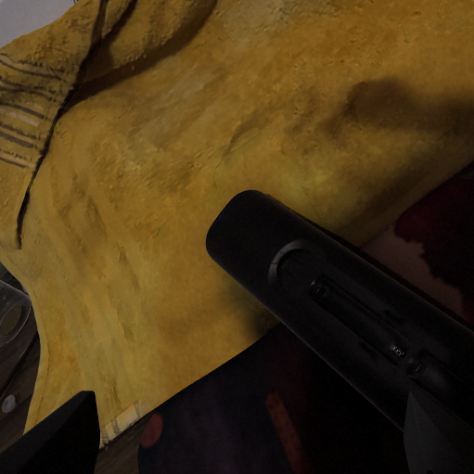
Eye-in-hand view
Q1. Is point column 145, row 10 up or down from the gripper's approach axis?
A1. up

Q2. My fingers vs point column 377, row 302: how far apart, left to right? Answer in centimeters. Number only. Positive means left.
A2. -4.9

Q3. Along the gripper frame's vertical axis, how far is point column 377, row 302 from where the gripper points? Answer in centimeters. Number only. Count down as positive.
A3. 3.1

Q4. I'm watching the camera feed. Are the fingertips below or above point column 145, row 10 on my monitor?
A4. below

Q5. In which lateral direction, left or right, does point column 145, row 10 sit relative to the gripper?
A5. left

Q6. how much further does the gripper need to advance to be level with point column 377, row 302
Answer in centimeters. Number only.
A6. 8.9

